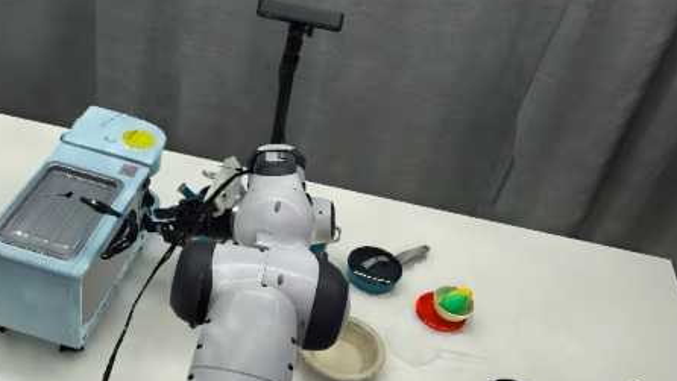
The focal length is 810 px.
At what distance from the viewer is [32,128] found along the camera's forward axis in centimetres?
182.4

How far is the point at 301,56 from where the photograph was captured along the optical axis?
190.4 centimetres

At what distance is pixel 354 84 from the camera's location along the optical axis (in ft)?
6.338

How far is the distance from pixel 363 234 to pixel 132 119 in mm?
550

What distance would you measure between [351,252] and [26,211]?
65.3 cm

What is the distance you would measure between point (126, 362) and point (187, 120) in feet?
2.758

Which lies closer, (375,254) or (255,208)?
(255,208)

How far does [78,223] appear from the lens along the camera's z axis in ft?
4.338

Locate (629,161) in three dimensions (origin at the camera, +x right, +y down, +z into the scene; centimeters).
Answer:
(67.6, -6.5, 198.9)

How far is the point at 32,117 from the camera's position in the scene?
2106 mm

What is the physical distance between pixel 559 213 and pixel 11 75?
142.6cm

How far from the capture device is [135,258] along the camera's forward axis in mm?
1563

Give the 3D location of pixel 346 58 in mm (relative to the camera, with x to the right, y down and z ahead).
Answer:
(17, -302, 1894)

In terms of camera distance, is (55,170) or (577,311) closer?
(55,170)

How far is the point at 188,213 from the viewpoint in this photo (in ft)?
4.877

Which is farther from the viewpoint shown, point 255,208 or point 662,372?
point 662,372

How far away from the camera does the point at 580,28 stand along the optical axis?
1.787 metres
